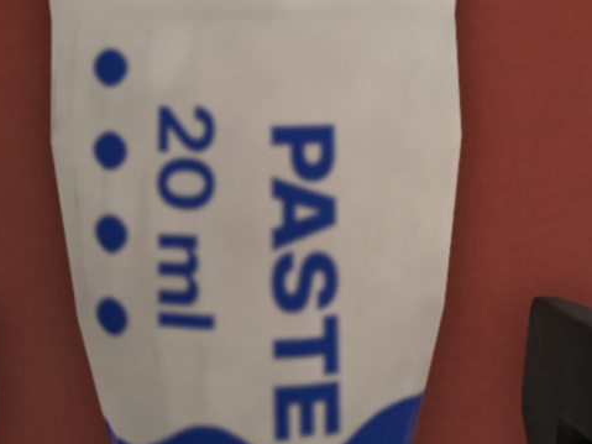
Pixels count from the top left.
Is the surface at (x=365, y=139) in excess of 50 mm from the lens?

yep

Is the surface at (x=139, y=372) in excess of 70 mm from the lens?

yep

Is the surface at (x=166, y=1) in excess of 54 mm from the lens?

yep

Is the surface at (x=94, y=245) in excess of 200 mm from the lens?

nope

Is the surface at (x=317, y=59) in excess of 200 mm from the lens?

nope

